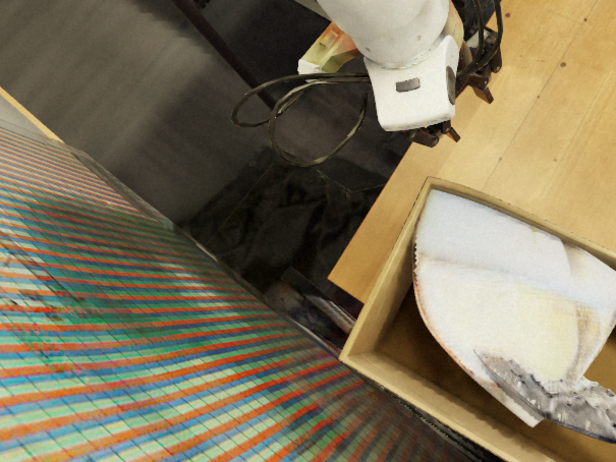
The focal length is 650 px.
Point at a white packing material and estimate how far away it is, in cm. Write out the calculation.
Position in the image: (510, 271)
Edge pixels: (507, 407), (579, 248)
Apparent span = √((579 - 507)² + (407 - 248)²) = 175 px
Real span ≈ 20.1 cm
Depth = focal length · real span / apparent span = 650 · 20.1 / 175 = 74.7 cm
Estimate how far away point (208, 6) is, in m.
2.36
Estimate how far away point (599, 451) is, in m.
0.95
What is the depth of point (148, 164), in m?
2.26
